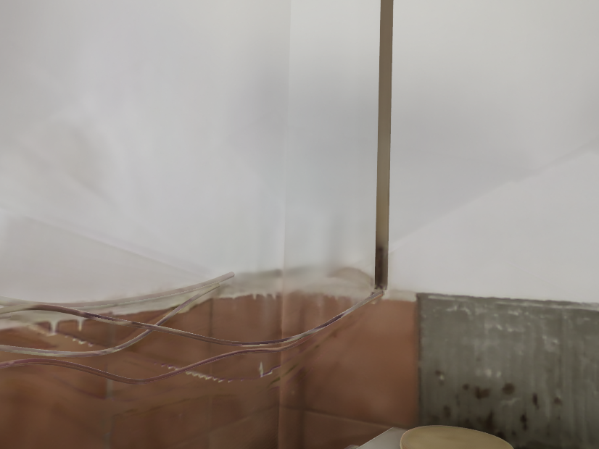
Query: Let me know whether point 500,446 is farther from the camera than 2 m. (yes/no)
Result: no
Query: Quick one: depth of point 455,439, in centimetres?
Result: approximately 88.9 cm
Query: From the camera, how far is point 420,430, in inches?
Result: approximately 36.2 in
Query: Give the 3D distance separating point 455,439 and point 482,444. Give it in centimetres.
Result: approximately 3.5 cm
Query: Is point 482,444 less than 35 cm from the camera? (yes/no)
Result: no
